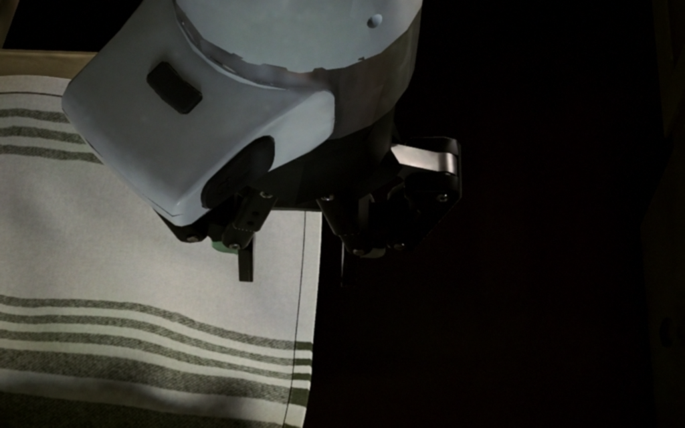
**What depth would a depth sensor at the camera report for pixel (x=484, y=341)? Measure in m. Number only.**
1.75

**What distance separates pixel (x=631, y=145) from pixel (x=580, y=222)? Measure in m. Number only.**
0.14

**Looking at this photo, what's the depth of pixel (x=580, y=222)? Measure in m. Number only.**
1.83

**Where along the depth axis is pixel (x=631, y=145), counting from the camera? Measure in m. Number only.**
1.89

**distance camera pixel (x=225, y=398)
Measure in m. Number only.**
0.70

